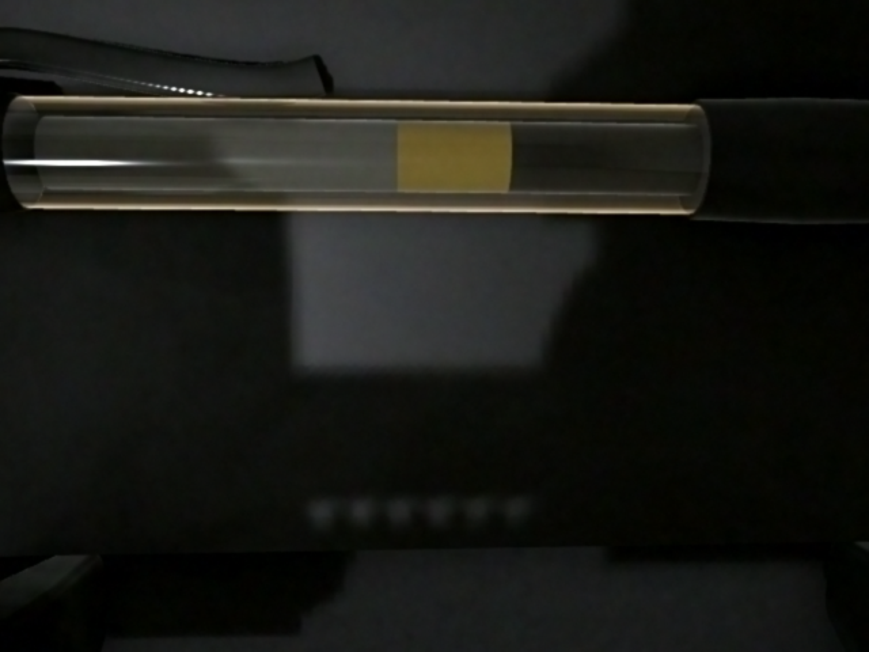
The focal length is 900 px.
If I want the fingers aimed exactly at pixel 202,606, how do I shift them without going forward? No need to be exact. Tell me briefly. Roughly 3 cm left and 0 cm down.
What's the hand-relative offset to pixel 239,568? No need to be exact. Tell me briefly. Roughly 3 cm left, 0 cm up and 1 cm forward.
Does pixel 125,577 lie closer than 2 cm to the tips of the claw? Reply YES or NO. NO
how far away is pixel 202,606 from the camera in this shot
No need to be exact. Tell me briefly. The camera is 11 cm from pixel 202,606.
